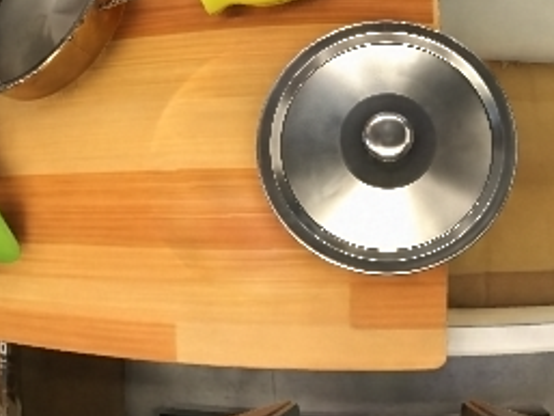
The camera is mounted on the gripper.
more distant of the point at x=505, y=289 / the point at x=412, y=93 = the point at x=505, y=289
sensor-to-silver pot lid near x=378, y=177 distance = 18.0 cm
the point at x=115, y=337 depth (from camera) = 20.1 cm
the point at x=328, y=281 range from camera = 18.5 cm
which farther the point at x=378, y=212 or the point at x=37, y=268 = the point at x=37, y=268
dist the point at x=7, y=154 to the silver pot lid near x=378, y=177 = 17.4 cm
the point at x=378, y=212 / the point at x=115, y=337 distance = 12.0 cm
